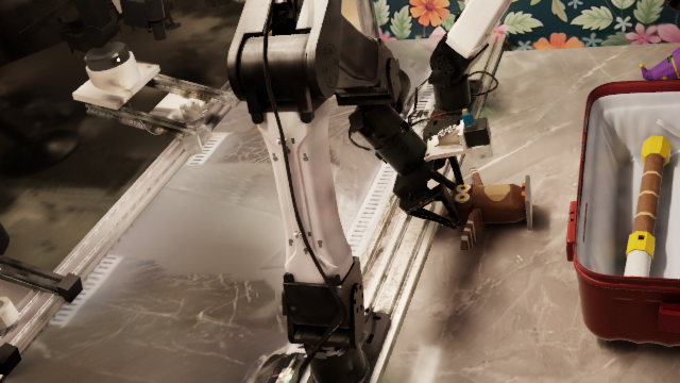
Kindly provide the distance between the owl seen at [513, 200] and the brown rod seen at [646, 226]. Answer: about 6.9 inches
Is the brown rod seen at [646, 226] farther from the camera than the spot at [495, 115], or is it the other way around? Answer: the spot at [495, 115]
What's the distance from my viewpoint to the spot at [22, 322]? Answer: about 41.2 inches
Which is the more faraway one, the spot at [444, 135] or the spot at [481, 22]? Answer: the spot at [481, 22]
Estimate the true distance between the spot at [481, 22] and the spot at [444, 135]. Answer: about 10.3 inches
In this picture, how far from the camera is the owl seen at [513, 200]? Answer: about 38.9 inches
